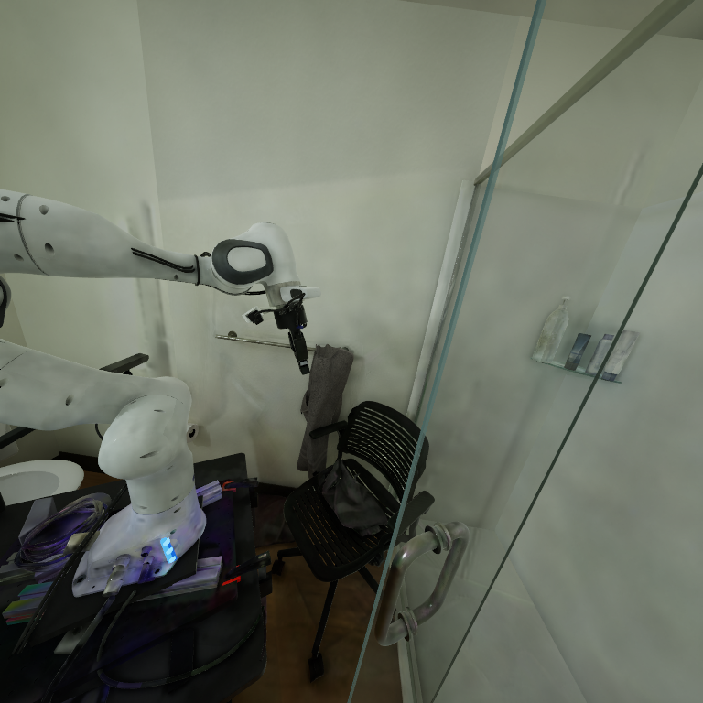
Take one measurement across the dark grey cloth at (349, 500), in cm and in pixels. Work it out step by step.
Physical span: about 19.3 cm
Opposite edges: (334, 511), (367, 489)
Span in pixels = sqrt((367 - 334)^2 + (511 - 489)^2) = 40 px
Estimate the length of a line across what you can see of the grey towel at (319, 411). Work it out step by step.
Physical span: about 22.0 cm
Opposite edges: (301, 407), (339, 416)
Span in pixels = sqrt((339 - 301)^2 + (416 - 407)^2) = 39 px
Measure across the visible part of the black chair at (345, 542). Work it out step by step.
Physical span: about 39.1 cm
Opposite edges: (288, 527), (384, 553)
Span in pixels = sqrt((384 - 288)^2 + (553 - 527)^2) = 99 px
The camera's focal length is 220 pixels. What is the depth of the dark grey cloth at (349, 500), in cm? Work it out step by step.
Distance from the camera = focal length * physical span / span in pixels = 220 * 19.3 / 40 = 106.2 cm
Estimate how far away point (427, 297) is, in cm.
106.6
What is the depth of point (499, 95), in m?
0.839
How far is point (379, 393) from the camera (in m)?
1.227
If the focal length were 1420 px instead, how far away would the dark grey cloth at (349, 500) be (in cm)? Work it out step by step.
Distance from the camera = focal length * physical span / span in pixels = 1420 * 19.3 / 40 = 685.1 cm
